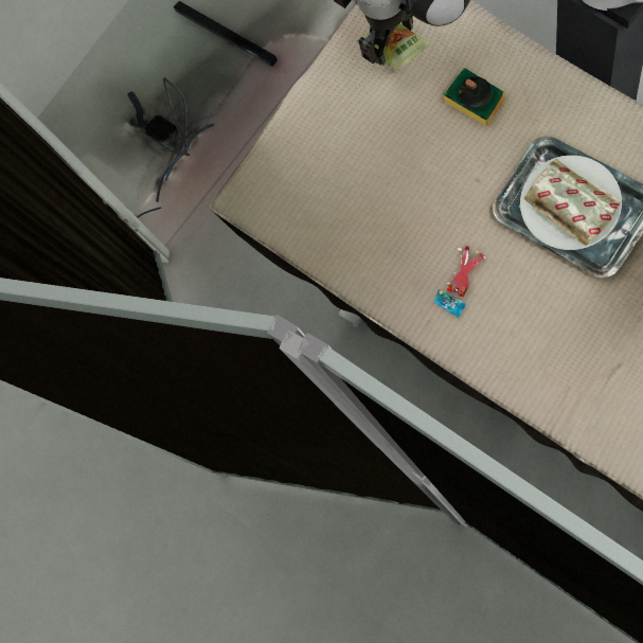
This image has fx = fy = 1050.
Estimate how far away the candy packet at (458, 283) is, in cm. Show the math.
True size ~ 12.9 cm
Opposite edges: (446, 310), (475, 248)
Size in the image = sqrt((475 - 446)**2 + (310 - 248)**2) = 68 px
Depth = focal length * true size / size in the image = 1050 * 12.9 / 68 = 199.2 cm
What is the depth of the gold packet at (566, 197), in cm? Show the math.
True size ~ 15.5 cm
Opposite edges: (537, 178), (606, 224)
Size in the image = sqrt((606 - 537)**2 + (224 - 178)**2) = 83 px
Depth = focal length * true size / size in the image = 1050 * 15.5 / 83 = 196.1 cm
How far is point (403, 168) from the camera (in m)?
1.993
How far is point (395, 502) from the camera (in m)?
2.523
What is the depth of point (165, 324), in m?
0.953
